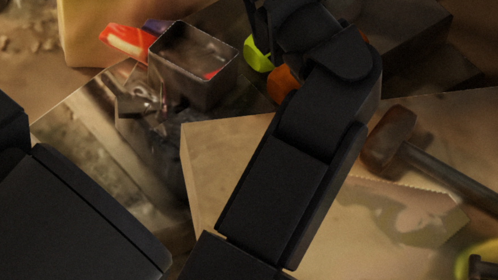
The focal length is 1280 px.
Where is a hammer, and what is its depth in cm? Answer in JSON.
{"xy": [397, 144], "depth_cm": 159.8}
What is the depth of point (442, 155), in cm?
163.6
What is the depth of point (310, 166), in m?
1.143
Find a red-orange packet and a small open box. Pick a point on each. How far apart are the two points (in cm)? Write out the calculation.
Red-orange packet: pixel (137, 49), depth ~ 198.3 cm
Small open box: pixel (198, 77), depth ~ 190.3 cm
Gap in the image plane ~ 10.6 cm
Depth gap = 198.3 - 190.3 = 8.0 cm
Distance = sqrt(gap in the image plane**2 + depth gap**2) = sqrt(10.6**2 + 8.0**2) = 13.3 cm
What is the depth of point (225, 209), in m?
1.164
